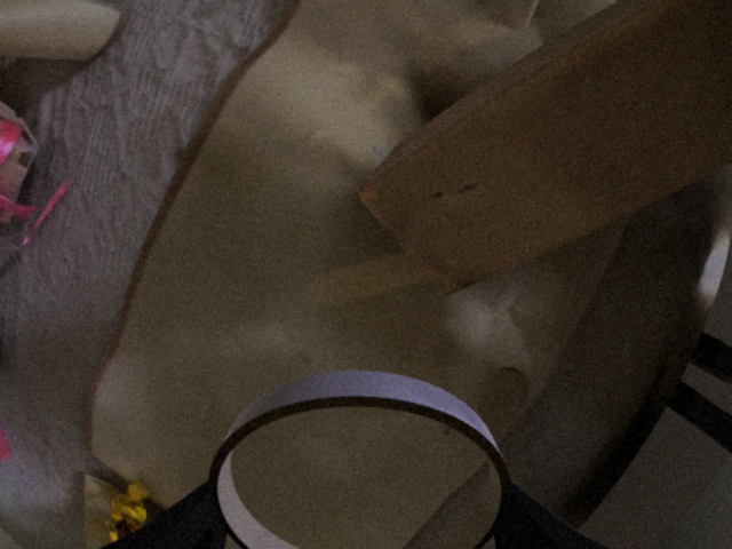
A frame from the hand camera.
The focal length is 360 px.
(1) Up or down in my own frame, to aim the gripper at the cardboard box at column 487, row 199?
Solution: up
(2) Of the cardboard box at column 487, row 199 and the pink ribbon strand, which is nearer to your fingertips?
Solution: the cardboard box
